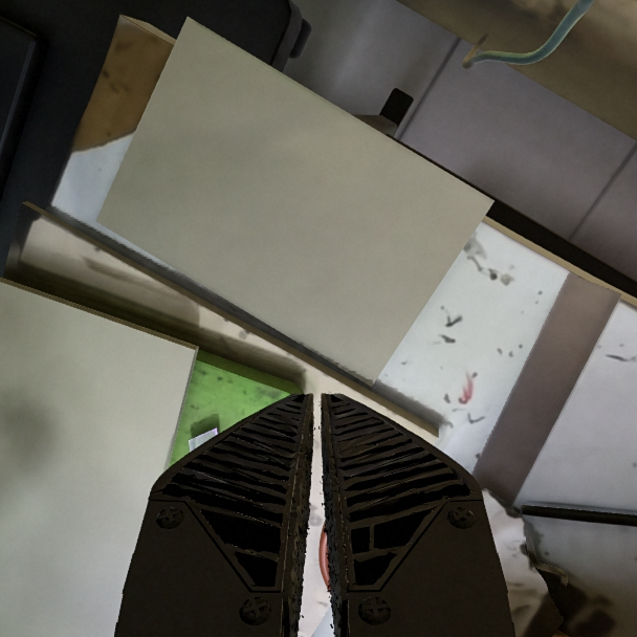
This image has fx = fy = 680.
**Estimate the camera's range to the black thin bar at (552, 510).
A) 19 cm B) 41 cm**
B

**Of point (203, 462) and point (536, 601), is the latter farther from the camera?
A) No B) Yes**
B

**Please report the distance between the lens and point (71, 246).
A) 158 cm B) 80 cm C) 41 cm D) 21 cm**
C

